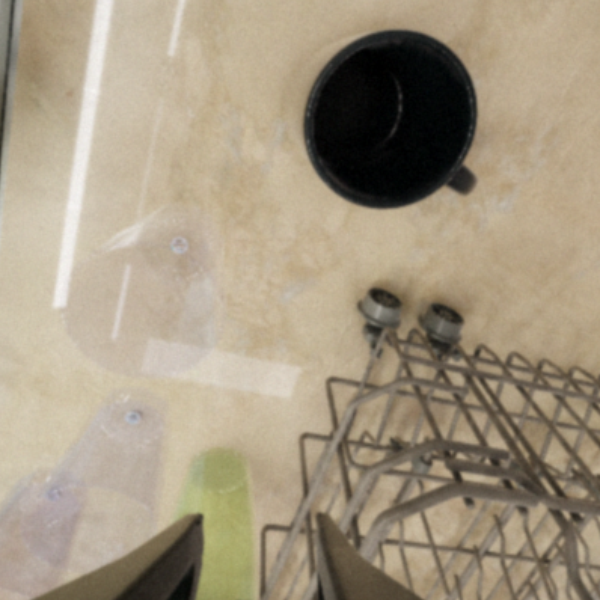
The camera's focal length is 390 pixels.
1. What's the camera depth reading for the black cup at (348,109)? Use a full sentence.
The distance between the lens and the black cup at (348,109) is 23.1 centimetres.
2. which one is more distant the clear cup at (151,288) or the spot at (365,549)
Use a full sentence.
Of the clear cup at (151,288) and the spot at (365,549), the more remote from the camera is the clear cup at (151,288).
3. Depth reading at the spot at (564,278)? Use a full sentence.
The depth of the spot at (564,278) is 32.9 centimetres.
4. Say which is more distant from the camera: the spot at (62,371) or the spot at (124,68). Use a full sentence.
Given the spot at (62,371) and the spot at (124,68), the farther one from the lens is the spot at (62,371).
